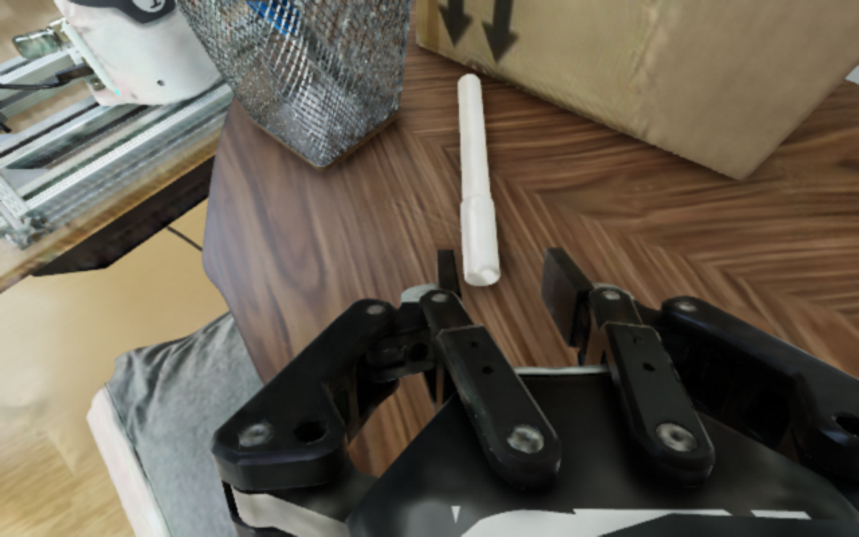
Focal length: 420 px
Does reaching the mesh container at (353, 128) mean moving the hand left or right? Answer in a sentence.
The mesh container at (353, 128) is positioned to the gripper's left.

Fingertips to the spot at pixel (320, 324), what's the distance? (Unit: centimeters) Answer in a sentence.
The spot at pixel (320, 324) lies roughly 8.8 centimeters from the fingertips.

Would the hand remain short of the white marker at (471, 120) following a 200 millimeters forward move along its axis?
No.

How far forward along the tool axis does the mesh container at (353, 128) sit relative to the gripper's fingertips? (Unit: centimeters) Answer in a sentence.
The fingertips would come level with the mesh container at (353, 128) after a forward move of 9.7 centimeters.

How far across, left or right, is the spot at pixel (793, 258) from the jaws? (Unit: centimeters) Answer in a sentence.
Measured sideways from the fingers, the position of the spot at pixel (793, 258) is 16.2 centimeters to the right.

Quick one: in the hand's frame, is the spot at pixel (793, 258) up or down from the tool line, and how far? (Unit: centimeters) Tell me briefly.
It's 1.5 centimeters down.

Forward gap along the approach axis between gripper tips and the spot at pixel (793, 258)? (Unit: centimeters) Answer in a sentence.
Measured along the approach axis, the fingertips are short of the spot at pixel (793, 258) by 4.5 centimeters.

